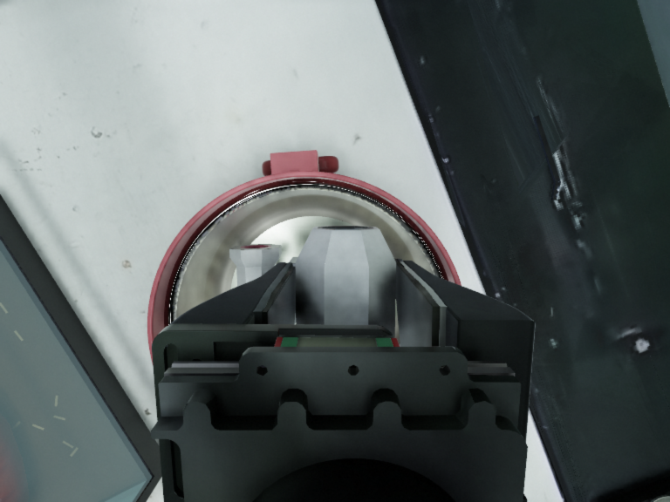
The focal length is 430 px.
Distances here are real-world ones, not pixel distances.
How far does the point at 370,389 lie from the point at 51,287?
237 millimetres

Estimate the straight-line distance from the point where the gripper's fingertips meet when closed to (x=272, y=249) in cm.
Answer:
5.8

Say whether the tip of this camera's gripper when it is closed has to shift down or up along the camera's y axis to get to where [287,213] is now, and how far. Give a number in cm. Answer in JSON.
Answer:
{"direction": "up", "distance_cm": 4.0}

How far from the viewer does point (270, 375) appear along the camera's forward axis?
95mm

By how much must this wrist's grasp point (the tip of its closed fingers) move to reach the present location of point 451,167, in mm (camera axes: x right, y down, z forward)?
(65, -68, 63)

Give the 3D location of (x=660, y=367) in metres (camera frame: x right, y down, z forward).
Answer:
(0.202, 0.072, 0.265)

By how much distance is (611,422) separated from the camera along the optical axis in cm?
27.0

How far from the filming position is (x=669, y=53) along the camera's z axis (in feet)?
0.81

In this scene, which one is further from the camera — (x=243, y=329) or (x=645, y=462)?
(x=645, y=462)

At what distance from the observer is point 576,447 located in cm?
27.3

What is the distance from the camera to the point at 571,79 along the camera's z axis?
0.24 m

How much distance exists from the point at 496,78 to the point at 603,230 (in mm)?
111

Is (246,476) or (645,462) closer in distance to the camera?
(246,476)

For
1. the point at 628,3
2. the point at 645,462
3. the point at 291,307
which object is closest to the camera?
the point at 291,307

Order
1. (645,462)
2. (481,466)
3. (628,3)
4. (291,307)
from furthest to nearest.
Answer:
(645,462)
(628,3)
(291,307)
(481,466)

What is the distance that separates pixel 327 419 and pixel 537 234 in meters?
0.21

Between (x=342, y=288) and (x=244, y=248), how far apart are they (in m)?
0.08

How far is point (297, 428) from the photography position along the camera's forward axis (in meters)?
0.09

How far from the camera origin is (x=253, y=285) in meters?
0.15

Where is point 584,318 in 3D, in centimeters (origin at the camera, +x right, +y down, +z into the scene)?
(15.3, 4.2, 26.3)

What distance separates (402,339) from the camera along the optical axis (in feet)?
0.55

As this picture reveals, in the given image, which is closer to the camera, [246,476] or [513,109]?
[246,476]

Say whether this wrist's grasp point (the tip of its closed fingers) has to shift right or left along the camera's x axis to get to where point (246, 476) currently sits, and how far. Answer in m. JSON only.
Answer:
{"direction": "left", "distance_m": 0.024}

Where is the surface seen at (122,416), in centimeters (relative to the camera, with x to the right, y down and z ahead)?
(-12.7, 9.9, 25.6)

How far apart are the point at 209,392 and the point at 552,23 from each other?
0.26m

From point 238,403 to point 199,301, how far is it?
15.3cm

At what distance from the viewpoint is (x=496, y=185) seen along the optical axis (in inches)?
10.02
